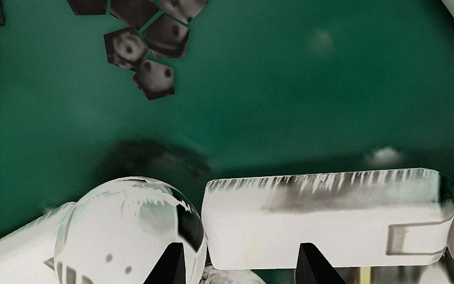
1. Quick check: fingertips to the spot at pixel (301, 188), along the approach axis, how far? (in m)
0.065 m
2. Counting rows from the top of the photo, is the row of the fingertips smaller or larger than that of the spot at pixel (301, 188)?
larger
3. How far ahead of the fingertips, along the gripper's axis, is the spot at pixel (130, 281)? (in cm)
2.0 cm
